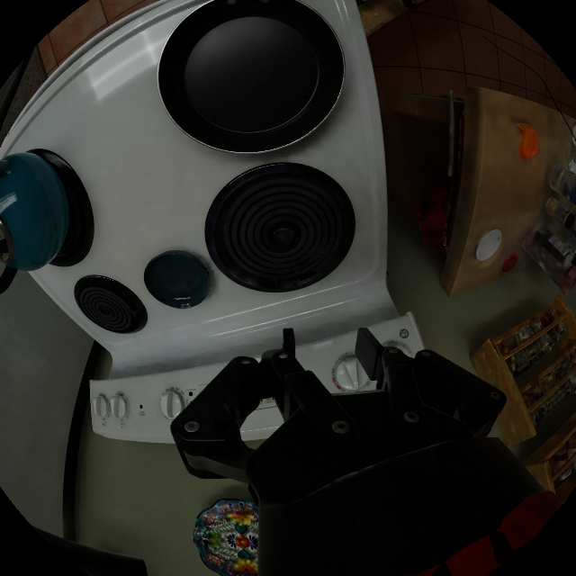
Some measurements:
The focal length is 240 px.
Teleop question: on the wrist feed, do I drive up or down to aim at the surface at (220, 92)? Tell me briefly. Up from the camera's view.
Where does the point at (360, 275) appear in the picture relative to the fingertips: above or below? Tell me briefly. In the picture, the point at (360, 275) is above the fingertips.
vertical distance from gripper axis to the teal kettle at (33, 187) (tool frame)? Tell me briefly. Target offset 6.4 inches up.
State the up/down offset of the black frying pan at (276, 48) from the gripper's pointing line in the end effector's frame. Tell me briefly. Offset is 11.9 inches up.
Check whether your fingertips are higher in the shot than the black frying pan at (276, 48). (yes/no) No.
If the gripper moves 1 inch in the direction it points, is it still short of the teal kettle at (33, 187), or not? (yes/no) yes
